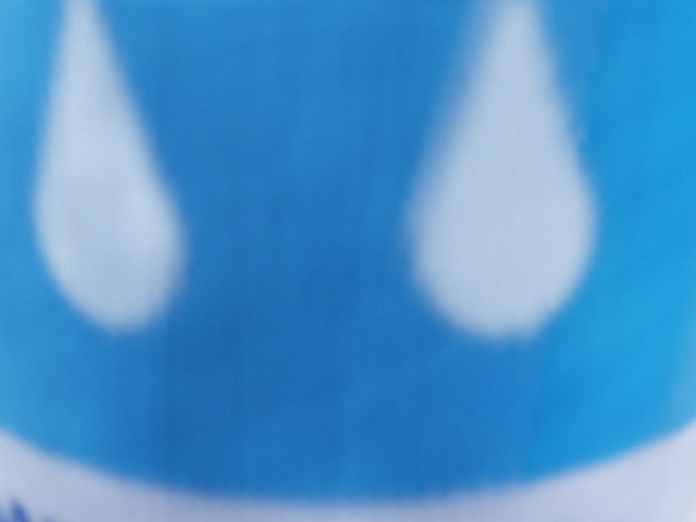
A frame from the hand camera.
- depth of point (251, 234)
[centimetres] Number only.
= 2.9
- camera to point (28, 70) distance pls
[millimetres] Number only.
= 30
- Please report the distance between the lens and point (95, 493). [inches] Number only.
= 1.4
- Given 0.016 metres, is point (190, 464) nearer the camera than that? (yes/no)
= no
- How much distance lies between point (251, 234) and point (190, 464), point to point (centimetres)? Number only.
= 1.4
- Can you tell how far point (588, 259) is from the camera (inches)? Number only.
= 1.2
